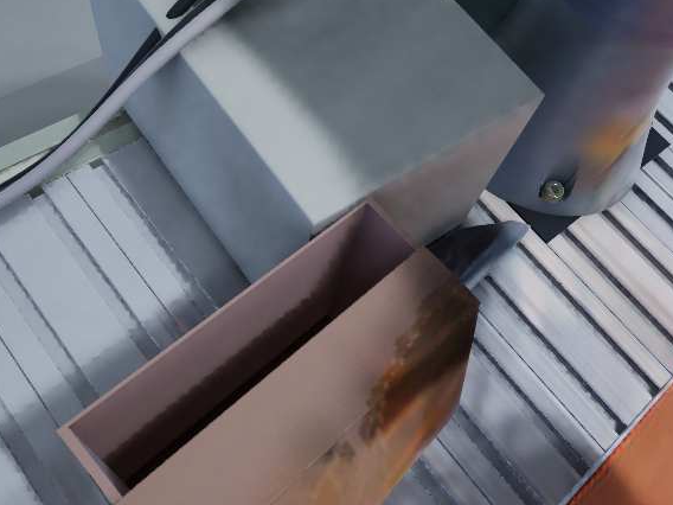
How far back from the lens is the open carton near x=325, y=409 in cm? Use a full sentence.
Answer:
From the viewpoint of this photo, the open carton near x=325, y=409 is 27.2 cm away.
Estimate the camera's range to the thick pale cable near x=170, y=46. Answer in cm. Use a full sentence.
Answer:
The distance from the camera to the thick pale cable near x=170, y=46 is 34.1 cm.
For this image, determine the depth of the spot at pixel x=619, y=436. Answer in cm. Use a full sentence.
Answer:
Along the camera's viewing axis, the spot at pixel x=619, y=436 is 45.1 cm out.
